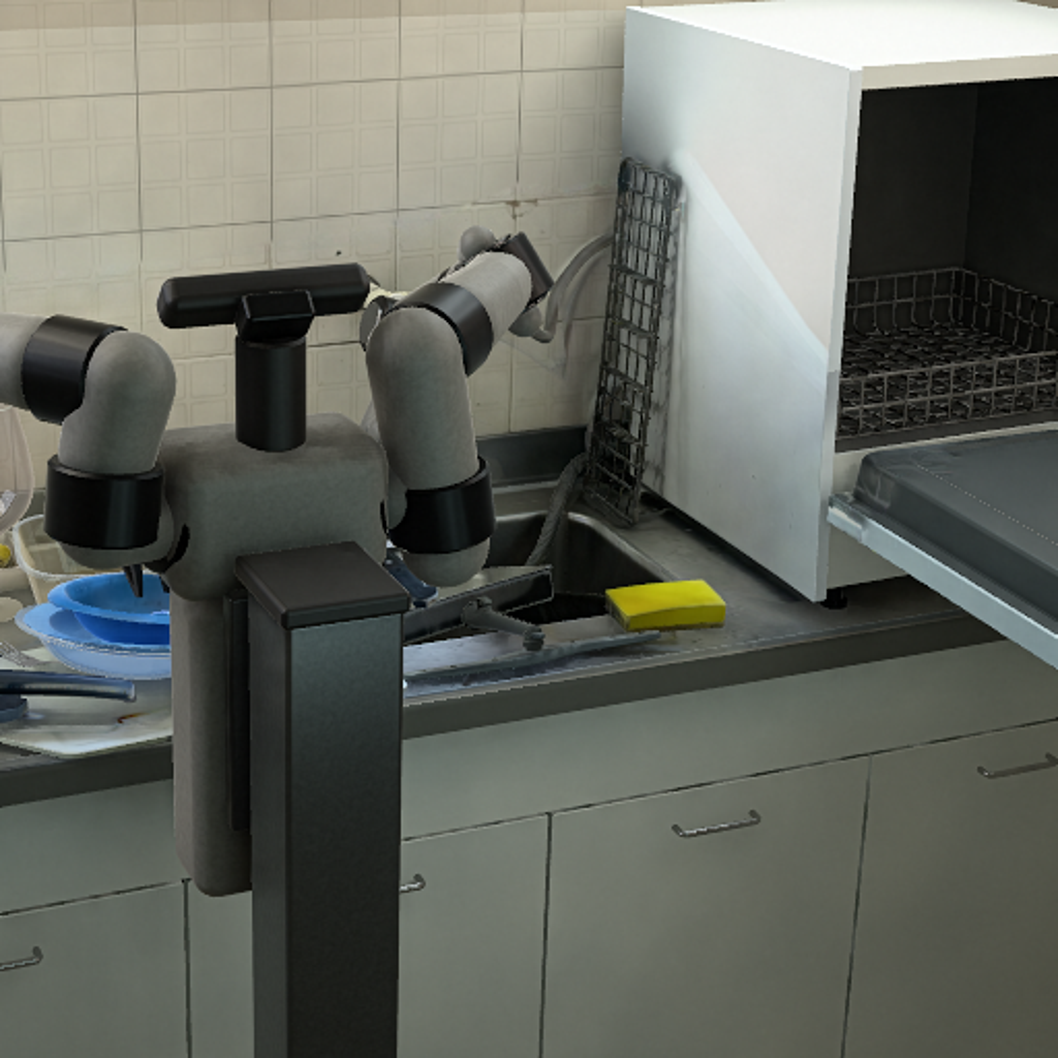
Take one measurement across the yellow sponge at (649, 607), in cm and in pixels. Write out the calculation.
Physical span ≈ 13.1 cm
Edge pixels: (607, 611), (725, 602)
Apparent span = √((725 − 607)² + (611 − 602)²) = 118 px
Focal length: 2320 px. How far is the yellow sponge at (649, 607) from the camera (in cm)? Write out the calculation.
Depth = focal length × physical span / apparent span = 2320 × 13.1 / 118 = 257.6 cm
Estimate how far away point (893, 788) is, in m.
2.742
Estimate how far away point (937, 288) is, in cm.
307.0
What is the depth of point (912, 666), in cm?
268.9
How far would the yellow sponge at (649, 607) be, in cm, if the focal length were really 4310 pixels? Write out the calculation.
Depth = focal length × physical span / apparent span = 4310 × 13.1 / 118 = 478.5 cm
